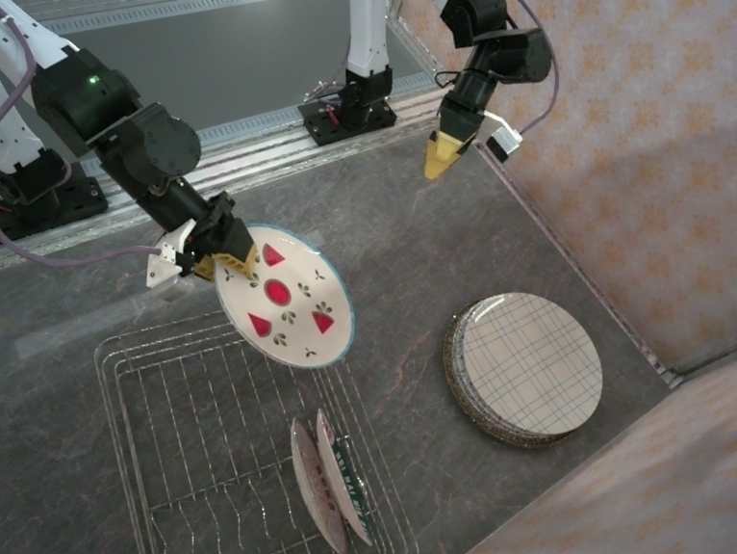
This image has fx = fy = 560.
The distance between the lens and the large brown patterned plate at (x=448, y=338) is 96.1 centimetres.
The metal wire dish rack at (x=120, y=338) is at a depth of 74.3 centimetres.
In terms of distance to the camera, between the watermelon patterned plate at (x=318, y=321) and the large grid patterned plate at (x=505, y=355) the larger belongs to the large grid patterned plate.
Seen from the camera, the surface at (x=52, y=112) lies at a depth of 54.3 centimetres.
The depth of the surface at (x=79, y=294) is 87.3 centimetres.
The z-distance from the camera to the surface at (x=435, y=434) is 89.5 centimetres.
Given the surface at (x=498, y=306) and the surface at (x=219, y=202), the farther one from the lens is the surface at (x=498, y=306).
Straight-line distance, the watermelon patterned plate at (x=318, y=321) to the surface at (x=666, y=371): 72.9 centimetres.
